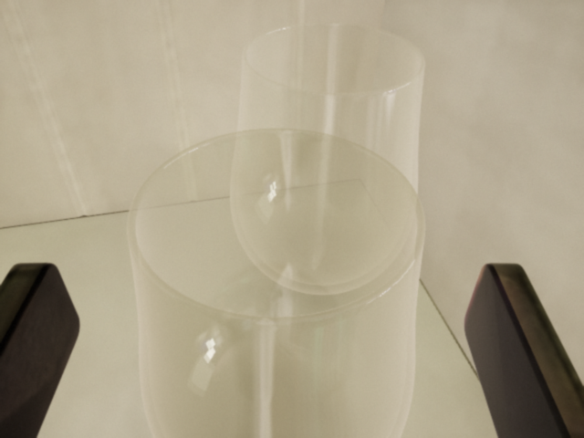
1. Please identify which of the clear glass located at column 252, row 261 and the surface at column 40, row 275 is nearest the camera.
the surface at column 40, row 275
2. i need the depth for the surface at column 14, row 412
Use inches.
3.2 in
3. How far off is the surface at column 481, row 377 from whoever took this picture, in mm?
95 mm
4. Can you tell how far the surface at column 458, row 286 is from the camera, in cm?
21.2 cm
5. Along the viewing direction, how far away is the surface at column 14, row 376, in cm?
8.1 cm
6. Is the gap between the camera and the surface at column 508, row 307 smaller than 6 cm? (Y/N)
N
